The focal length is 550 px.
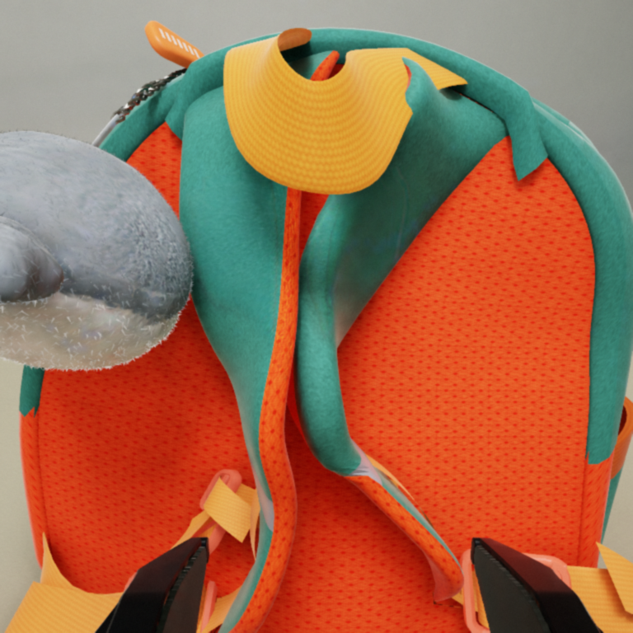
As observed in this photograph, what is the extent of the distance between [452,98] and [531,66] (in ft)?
5.267

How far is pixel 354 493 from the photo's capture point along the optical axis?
217mm

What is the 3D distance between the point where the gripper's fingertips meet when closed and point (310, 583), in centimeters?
12.5

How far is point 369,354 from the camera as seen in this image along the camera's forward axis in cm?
20.7

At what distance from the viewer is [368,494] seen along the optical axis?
0.593ft

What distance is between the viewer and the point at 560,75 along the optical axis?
1.584 m

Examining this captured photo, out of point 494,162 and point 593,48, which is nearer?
point 494,162

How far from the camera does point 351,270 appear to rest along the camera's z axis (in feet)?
0.574

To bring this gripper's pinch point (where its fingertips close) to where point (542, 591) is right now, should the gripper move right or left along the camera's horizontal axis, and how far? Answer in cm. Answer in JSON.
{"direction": "right", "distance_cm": 3.0}

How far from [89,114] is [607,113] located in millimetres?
1492

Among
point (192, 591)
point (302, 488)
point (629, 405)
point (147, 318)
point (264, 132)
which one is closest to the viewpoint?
point (192, 591)

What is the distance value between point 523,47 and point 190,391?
1.628 m

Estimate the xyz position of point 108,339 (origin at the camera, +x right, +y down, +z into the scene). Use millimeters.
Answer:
(-53, 6, 140)

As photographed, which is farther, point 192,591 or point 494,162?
point 494,162

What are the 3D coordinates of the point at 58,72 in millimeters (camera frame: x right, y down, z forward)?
(-562, -534, 1201)

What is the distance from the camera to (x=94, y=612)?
22.5 centimetres

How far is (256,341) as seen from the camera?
0.154 m

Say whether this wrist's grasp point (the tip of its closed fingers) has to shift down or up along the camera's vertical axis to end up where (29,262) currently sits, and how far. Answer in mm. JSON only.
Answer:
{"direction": "up", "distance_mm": 59}

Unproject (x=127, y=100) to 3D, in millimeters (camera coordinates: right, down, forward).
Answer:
(-436, -499, 1268)

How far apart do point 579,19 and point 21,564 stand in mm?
1790

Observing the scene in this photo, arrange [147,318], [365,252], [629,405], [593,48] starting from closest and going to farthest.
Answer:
1. [147,318]
2. [365,252]
3. [629,405]
4. [593,48]

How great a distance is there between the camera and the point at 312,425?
0.527 feet

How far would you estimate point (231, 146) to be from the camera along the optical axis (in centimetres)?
16.7

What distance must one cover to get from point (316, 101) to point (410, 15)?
57.57 inches

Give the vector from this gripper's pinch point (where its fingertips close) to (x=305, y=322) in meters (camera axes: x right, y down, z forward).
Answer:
(-0.008, -0.047, 0.040)

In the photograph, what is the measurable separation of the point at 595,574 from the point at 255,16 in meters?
1.346

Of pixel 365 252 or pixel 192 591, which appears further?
pixel 365 252
